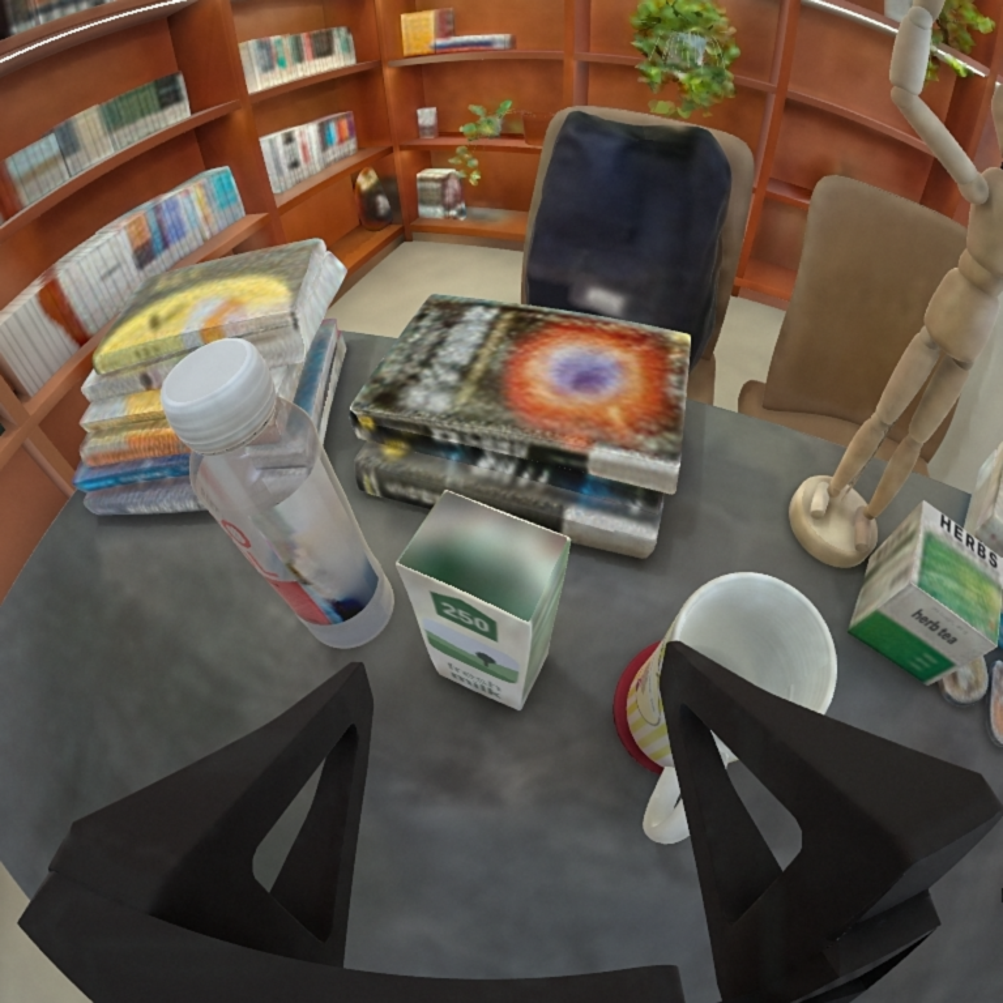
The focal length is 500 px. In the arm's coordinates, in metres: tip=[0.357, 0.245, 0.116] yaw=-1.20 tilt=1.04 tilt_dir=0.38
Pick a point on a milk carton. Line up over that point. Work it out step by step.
Milk carton: pixel (508, 563)
Going straight down, the gripper lands at: (516, 758)
Offset right in the picture ≈ 0.000 m
Offset up in the picture ≈ 0.052 m
Picture right, in the arm's axes = (cos(yaw), sin(yaw)) = (cos(-1.20), sin(-1.20)) = (0.362, -0.932)
Picture up, in the arm's axes = (-sin(yaw), cos(yaw)) = (0.932, 0.362)
Move = offset right × picture right + offset up × picture up = 0.000 × (0.362, -0.932) + 0.052 × (0.932, 0.362) = (0.048, 0.019) m
Target = tip + move = (0.357, 0.245) + (0.048, 0.019) = (0.405, 0.264) m
Distance to move = √(0.048² + 0.019²) = 0.052 m
Lined up before the move (within 0.02 m)? 0.052 ≥ 0.02, so no
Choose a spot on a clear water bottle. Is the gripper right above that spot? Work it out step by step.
Clear water bottle: pixel (274, 517)
Going straight down, the gripper lands at: (516, 758)
Offset right in the picture ≈ -0.088 m
Offset up in the picture ≈ 0.069 m
Picture right, in the arm's axes = (cos(yaw), sin(yaw)) = (cos(-1.20), sin(-1.20)) = (0.362, -0.932)
Picture up, in the arm's axes = (-sin(yaw), cos(yaw)) = (0.932, 0.362)
Move = offset right × picture right + offset up × picture up = -0.088 × (0.362, -0.932) + 0.069 × (0.932, 0.362) = (0.032, 0.107) m
Target = tip + move = (0.357, 0.245) + (0.032, 0.107) = (0.389, 0.352) m
Distance to move = √(0.032² + 0.107²) = 0.112 m
Lined up (within 0.02 m)? 0.112 ≥ 0.02, so no
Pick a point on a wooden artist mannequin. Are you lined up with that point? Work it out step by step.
Wooden artist mannequin: pixel (954, 327)
Going straight down, the gripper lands at: (516, 758)
Offset right in the picture ≈ 0.232 m
Offset up in the picture ≈ 0.133 m
Picture right, in the arm's axes = (cos(yaw), sin(yaw)) = (cos(-1.20), sin(-1.20)) = (0.362, -0.932)
Picture up, in the arm's axes = (-sin(yaw), cos(yaw)) = (0.932, 0.362)
Move = offset right × picture right + offset up × picture up = 0.232 × (0.362, -0.932) + 0.133 × (0.932, 0.362) = (0.208, -0.168) m
Target = tip + move = (0.357, 0.245) + (0.208, -0.168) = (0.565, 0.077) m
Distance to move = √(0.208² + (-0.168)²) = 0.267 m
Lined up (within 0.02 m)? 0.267 ≥ 0.02, so no
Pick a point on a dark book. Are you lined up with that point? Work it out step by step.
Dark book: pixel (461, 362)
Going straight down, the gripper lands at: (516, 758)
Offset right in the picture ≈ -0.029 m
Offset up in the picture ≈ 0.264 m
Picture right, in the arm's axes = (cos(yaw), sin(yaw)) = (cos(-1.20), sin(-1.20)) = (0.362, -0.932)
Picture up, in the arm's axes = (-sin(yaw), cos(yaw)) = (0.932, 0.362)
Move = offset right × picture right + offset up × picture up = -0.029 × (0.362, -0.932) + 0.264 × (0.932, 0.362) = (0.236, 0.123) m
Target = tip + move = (0.357, 0.245) + (0.236, 0.123) = (0.593, 0.368) m
Distance to move = √(0.236² + 0.123²) = 0.266 m
Lined up (within 0.02 m)? 0.266 ≥ 0.02, so no
